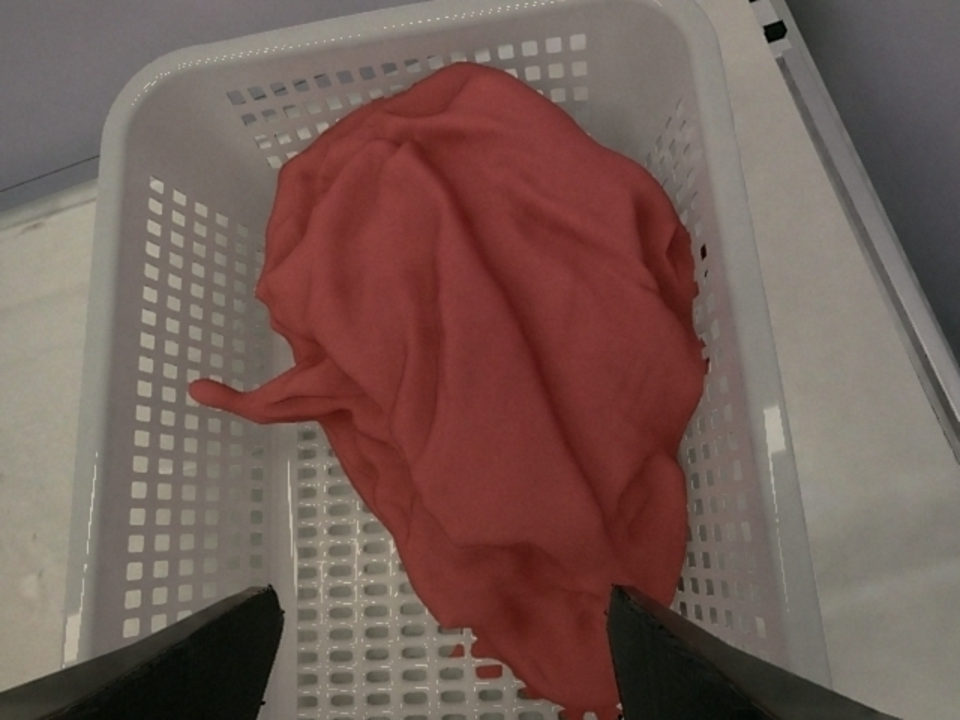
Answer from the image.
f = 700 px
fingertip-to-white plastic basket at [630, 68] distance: 261 mm.
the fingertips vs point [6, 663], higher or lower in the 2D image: Higher.
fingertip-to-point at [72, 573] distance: 202 mm.
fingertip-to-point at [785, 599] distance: 146 mm.
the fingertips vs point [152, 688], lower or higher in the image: Higher.
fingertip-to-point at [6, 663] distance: 368 mm.
